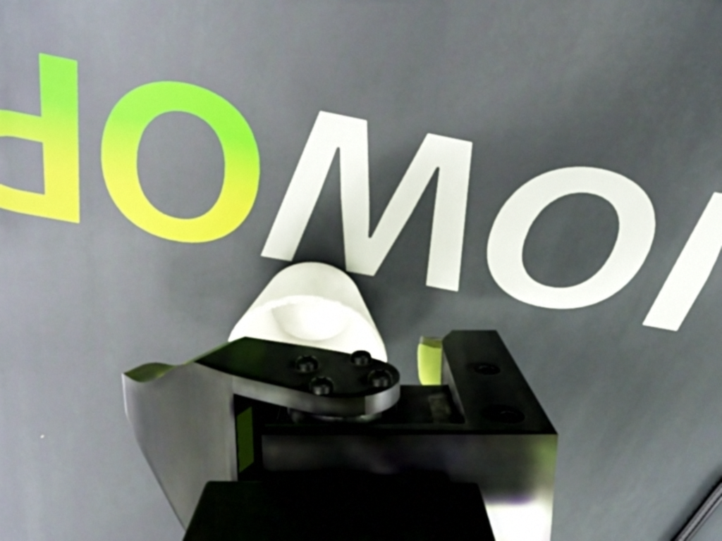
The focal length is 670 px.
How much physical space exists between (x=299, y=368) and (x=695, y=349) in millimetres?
131

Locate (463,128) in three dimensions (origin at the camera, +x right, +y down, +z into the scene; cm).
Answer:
(2.3, -3.2, 14.9)

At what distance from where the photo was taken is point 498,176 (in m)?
0.155

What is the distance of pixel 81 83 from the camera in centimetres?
14.3

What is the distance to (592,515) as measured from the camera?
21.9 centimetres

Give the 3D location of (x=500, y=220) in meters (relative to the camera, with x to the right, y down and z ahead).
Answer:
(0.034, -0.012, 0.161)

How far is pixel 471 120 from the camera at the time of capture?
0.484 ft

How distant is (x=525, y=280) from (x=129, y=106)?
10.3 cm

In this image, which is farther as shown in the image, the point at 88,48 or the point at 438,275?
the point at 438,275

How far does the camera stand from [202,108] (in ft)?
0.479

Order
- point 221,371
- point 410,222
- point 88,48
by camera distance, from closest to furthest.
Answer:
point 221,371 → point 88,48 → point 410,222

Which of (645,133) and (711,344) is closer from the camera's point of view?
(645,133)

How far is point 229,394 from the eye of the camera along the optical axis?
0.097 metres

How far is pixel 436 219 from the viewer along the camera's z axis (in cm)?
16.1

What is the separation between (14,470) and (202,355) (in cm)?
14.0

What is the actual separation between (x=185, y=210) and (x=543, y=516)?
108 mm

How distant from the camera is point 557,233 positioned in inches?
6.41
